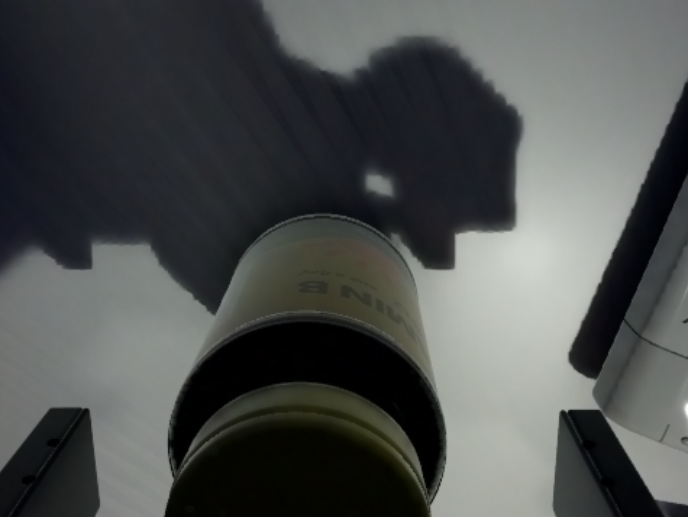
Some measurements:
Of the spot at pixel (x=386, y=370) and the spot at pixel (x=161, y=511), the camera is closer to the spot at pixel (x=386, y=370).
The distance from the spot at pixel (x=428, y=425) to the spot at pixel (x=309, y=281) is 1.5 in.
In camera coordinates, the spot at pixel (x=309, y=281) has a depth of 6.3 in.
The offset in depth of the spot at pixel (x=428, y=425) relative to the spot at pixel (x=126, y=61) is -2.5 in.
